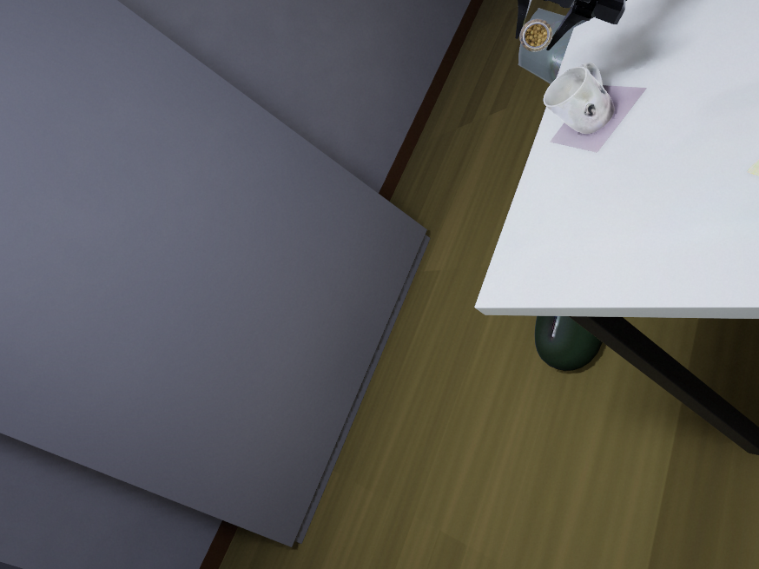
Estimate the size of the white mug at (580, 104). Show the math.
Physical span ≈ 10.6 cm
Edges: (564, 72), (593, 131)
Apparent span = √((593 - 564)² + (131 - 72)²) = 66 px
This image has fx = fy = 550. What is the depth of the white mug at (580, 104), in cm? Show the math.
Depth = focal length · physical span / apparent span = 550 · 10.6 / 66 = 88.3 cm
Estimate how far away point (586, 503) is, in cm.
129.9
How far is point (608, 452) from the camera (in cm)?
132.6
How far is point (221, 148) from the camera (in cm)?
208.2
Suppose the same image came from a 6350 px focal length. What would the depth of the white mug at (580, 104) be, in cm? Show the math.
Depth = focal length · physical span / apparent span = 6350 · 10.6 / 66 = 1019.8 cm
